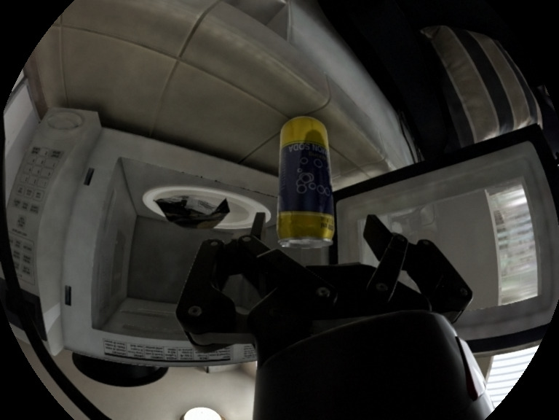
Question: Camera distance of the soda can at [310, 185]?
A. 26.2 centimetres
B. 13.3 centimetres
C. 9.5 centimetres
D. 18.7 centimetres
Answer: D

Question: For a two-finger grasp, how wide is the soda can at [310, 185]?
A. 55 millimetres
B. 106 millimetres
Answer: A

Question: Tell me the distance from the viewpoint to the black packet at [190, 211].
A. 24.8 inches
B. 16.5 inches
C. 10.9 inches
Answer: C

